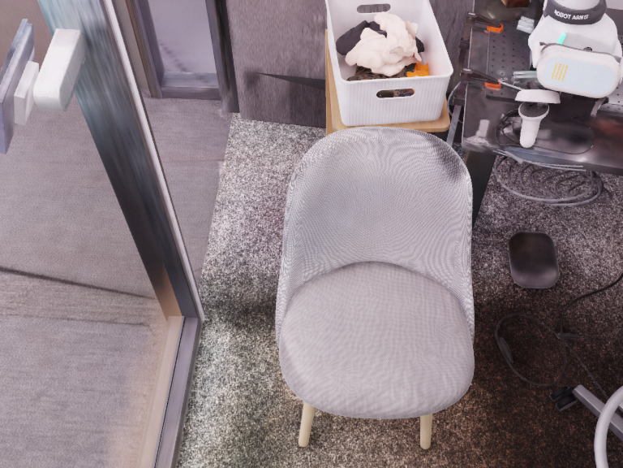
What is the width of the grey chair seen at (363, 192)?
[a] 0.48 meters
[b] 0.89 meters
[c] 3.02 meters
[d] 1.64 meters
a
